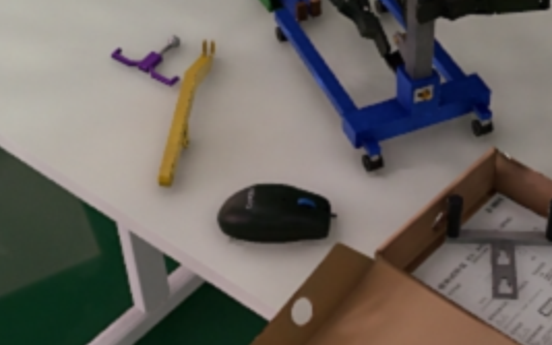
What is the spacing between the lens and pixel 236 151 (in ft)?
3.89

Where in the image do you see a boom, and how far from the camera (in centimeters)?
(191, 79), 120.6 centimeters

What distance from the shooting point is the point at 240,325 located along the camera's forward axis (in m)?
1.98

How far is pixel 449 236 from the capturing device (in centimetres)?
106.5

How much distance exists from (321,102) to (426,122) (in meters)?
0.13

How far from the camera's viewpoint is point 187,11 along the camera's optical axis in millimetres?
1364

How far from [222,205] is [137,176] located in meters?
0.11

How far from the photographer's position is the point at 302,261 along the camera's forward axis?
42.29 inches

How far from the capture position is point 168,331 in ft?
6.47

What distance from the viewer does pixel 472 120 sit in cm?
117.9

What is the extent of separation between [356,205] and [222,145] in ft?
0.53

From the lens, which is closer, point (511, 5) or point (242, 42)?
point (511, 5)

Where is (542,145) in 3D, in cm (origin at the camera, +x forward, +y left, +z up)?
(116.9, -27.1, 2.7)

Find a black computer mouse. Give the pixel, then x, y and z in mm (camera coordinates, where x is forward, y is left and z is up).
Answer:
[302,209], at (1080, -25, -35)

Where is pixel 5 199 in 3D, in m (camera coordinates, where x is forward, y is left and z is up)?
(2.224, 0.516, -0.051)

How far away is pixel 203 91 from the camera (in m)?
1.26

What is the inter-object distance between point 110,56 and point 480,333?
1.882 feet

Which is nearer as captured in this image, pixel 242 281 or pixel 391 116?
pixel 242 281

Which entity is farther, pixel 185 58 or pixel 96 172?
pixel 185 58
